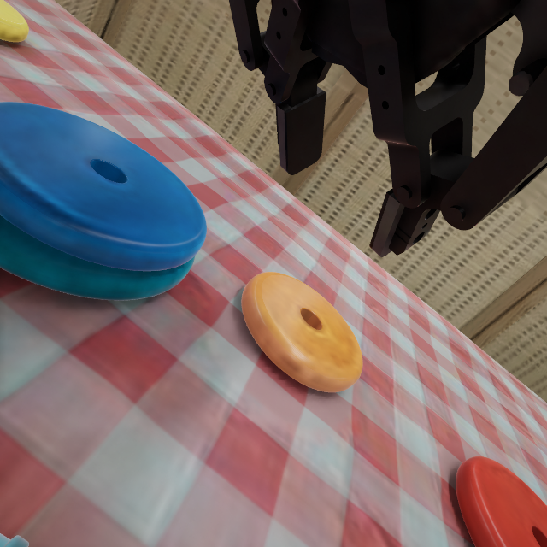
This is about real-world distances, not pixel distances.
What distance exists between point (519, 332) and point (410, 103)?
826 mm

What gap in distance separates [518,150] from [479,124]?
0.71m

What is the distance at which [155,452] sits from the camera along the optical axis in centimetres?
12.3

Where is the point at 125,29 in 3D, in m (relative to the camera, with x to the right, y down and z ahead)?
(-0.332, -0.546, 0.830)

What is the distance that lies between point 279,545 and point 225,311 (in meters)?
0.11

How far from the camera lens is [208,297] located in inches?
8.06

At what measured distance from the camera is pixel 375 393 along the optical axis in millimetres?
239

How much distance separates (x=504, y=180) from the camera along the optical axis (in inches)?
3.58

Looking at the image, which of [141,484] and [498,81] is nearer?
[141,484]

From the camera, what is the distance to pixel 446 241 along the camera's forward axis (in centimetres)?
73.1

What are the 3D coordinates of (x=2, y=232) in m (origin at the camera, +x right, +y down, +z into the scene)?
(-0.094, -0.014, 0.129)

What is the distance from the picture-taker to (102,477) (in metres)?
0.11

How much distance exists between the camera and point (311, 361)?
0.623ft

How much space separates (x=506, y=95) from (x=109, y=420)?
783 millimetres

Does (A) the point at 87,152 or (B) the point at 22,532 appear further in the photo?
(A) the point at 87,152

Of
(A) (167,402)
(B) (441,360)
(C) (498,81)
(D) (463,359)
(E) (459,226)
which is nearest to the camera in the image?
(E) (459,226)

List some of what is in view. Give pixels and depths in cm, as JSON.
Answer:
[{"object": "blue disc", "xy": [127, 195], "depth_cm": 16.7}, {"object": "orange disc", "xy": [282, 319], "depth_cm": 20.2}]

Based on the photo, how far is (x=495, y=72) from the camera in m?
0.64
